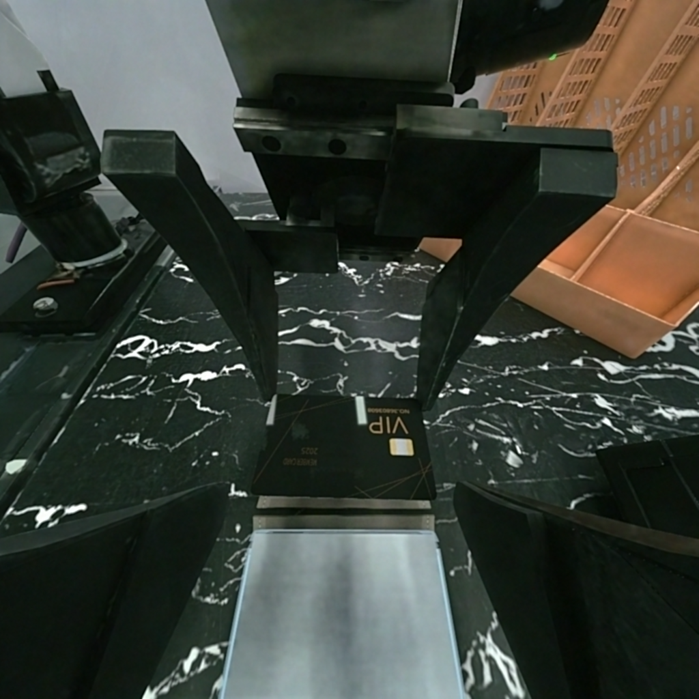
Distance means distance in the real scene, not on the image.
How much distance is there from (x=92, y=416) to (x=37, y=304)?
0.419 feet

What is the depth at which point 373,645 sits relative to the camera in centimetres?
11.5

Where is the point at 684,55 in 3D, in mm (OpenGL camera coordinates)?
(404, 355, -325)

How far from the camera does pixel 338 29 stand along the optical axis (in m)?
0.06

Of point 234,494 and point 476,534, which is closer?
point 476,534

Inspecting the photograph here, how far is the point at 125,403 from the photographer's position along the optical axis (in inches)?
8.28

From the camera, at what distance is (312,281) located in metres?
0.32

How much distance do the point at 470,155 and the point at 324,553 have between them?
0.17 m

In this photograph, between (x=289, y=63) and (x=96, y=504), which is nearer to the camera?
(x=289, y=63)

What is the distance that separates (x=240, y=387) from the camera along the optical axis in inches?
8.74

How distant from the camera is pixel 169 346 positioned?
0.818ft

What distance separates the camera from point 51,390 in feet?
0.72

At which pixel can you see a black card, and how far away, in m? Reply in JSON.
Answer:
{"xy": [302, 431], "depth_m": 0.143}

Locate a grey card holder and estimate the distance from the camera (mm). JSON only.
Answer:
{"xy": [401, 648], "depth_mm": 115}

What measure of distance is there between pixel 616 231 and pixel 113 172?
0.38 m

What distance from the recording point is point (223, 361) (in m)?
0.24

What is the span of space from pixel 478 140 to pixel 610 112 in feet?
1.82

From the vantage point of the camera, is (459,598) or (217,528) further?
(459,598)

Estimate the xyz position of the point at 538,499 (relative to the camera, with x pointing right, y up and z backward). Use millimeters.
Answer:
(121, -96, -172)
